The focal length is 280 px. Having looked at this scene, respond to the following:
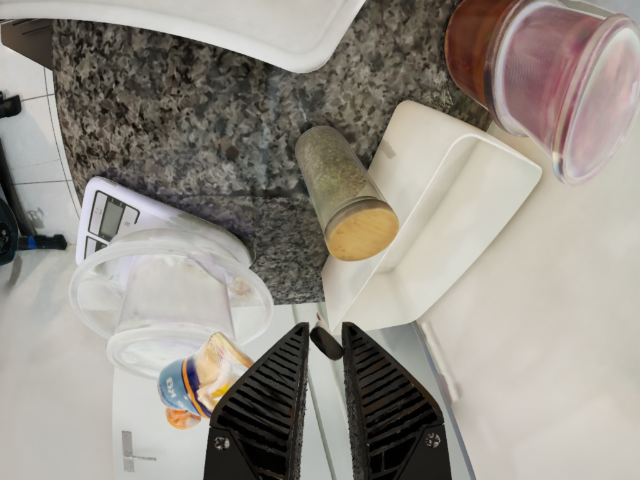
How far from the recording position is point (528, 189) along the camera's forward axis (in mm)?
253

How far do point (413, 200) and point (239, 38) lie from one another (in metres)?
0.182

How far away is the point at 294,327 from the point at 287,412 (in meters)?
0.036

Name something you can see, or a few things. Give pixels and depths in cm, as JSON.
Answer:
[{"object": "utensil", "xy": [323, 343], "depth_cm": 9.6}, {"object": "spice jar", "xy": [379, 229], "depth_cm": 18.8}]

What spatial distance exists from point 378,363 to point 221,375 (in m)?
0.144

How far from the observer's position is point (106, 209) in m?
0.229

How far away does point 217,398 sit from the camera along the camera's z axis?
0.583 ft

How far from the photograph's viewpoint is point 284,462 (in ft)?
0.205

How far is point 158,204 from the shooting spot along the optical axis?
0.256 m

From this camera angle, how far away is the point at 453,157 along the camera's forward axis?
0.323 m

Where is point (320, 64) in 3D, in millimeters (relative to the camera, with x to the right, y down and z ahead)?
(1, -123, 167)

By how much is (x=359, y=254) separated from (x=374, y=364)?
123 millimetres

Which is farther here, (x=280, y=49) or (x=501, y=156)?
(x=501, y=156)

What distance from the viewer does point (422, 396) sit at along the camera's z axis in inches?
2.91

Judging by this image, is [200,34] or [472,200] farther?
[472,200]

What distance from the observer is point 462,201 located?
0.346 m

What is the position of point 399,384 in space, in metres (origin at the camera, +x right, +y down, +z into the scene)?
(0.025, 0.046, 0.078)
